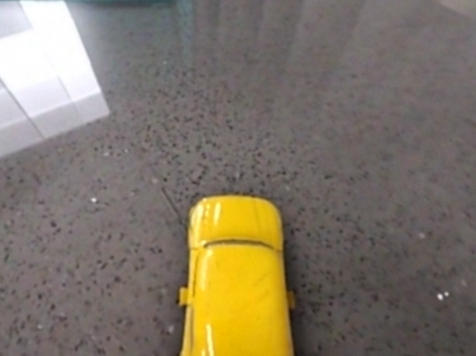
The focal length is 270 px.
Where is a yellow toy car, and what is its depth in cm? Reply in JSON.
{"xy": [229, 235], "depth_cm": 11.7}
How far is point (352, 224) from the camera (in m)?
0.150
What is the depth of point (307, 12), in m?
0.264
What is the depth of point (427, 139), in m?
0.181
